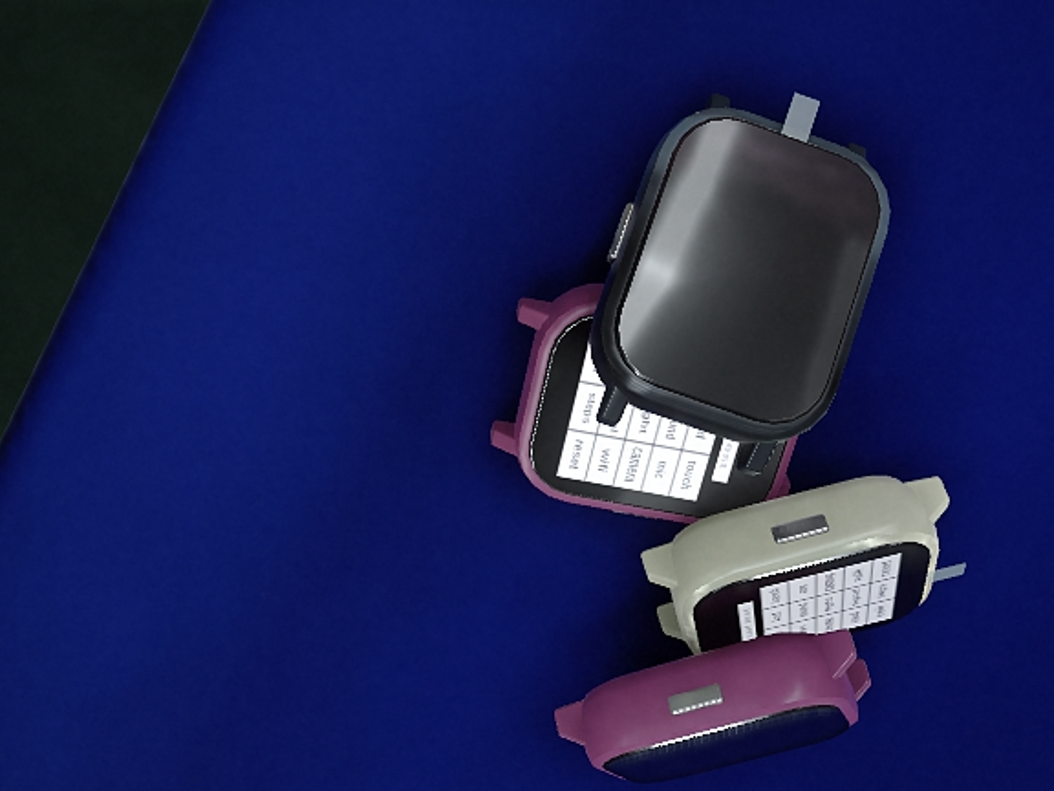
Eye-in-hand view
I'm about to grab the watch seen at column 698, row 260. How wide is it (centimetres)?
4.2
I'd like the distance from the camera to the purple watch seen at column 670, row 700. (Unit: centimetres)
19.1
